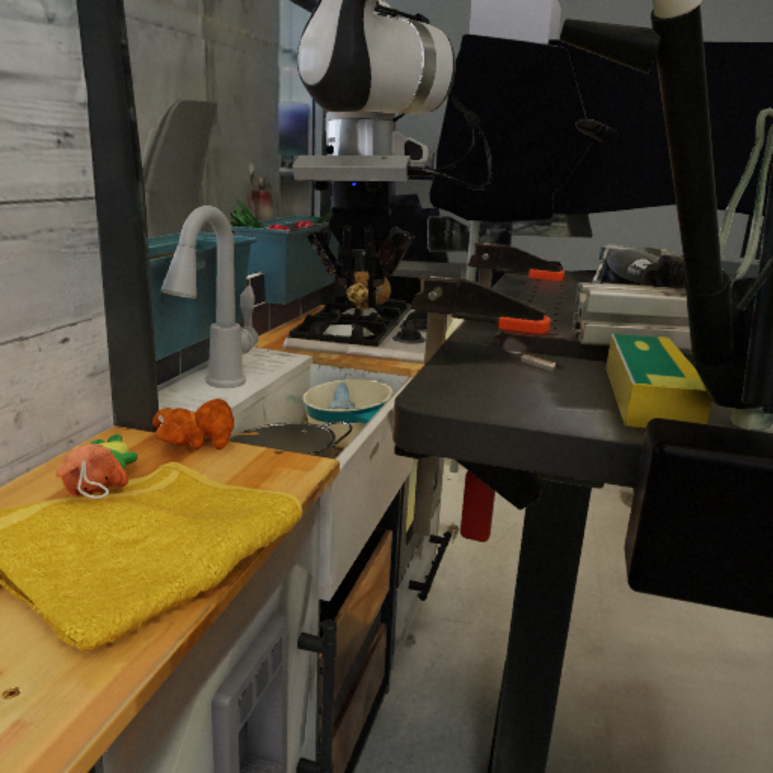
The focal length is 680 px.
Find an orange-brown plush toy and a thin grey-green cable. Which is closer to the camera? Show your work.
Orange-brown plush toy: pixel (221, 414), depth ≈ 67.1 cm
Thin grey-green cable: pixel (757, 213), depth ≈ 46.5 cm
Comparison: 46.5 < 67.1
Closer: thin grey-green cable
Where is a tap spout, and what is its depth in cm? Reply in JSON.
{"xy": [175, 281], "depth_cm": 72.6}
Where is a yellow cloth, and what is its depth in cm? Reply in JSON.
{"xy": [67, 582], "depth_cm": 44.2}
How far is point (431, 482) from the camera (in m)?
0.588
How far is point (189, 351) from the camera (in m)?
0.906
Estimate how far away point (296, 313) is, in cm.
123.6
